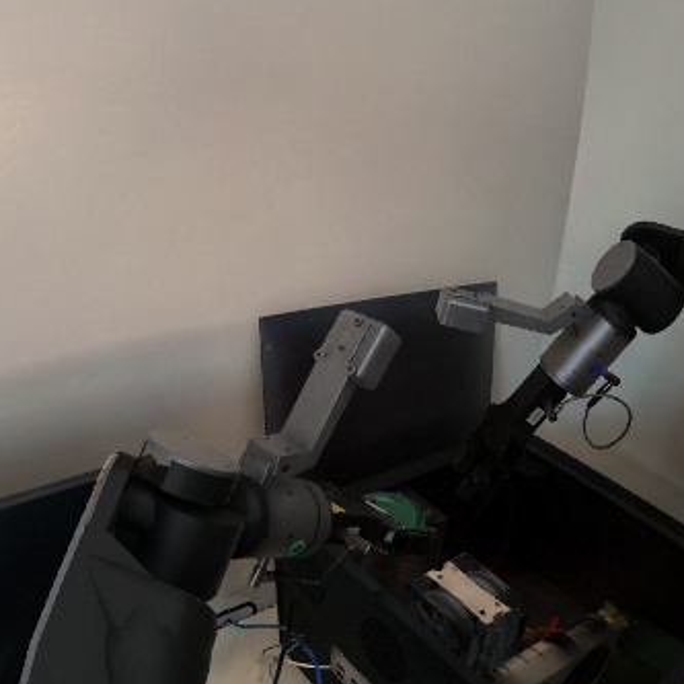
**Question:** At what distance from the camera does the surface at [654, 668] appear?
**Answer:** Approximately 606 millimeters.

**Question:** At what distance from the camera does the surface at [602, 656] appear?
**Answer:** Approximately 609 millimeters.

**Question:** At what distance from the camera does the surface at [266, 411] appear?
**Answer:** Approximately 702 millimeters.

